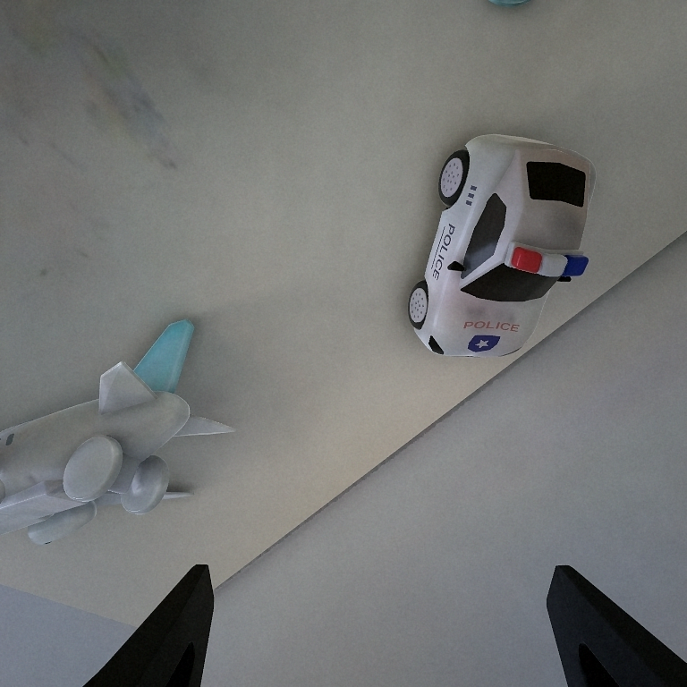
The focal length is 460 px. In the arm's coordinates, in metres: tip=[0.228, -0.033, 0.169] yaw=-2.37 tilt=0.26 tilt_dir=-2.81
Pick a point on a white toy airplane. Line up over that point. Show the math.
White toy airplane: pixel (102, 468)
Spot straight below the gripper: (275, 258)
Offset right in the picture: about -0.102 m
Offset up in the picture: about -0.069 m
Picture right, in the arm's axes = (cos(yaw), sin(yaw)) = (cos(-2.37), sin(-2.37)) = (-0.717, -0.697)
Picture up, in the arm's axes = (-sin(yaw), cos(yaw)) = (0.697, -0.717)
Move = offset right * picture right + offset up * picture up = -0.102 * (-0.717, -0.697) + (-0.069) * (0.697, -0.717) = (0.025, 0.121) m
New position = tip + move = (0.228, -0.033) + (0.025, 0.121) = (0.253, 0.088) m
Length of the move = sqrt(0.025^2 + 0.121^2) = 0.124 m
Lined up already (within 0.02 m)? 0.124 >= 0.02, so no
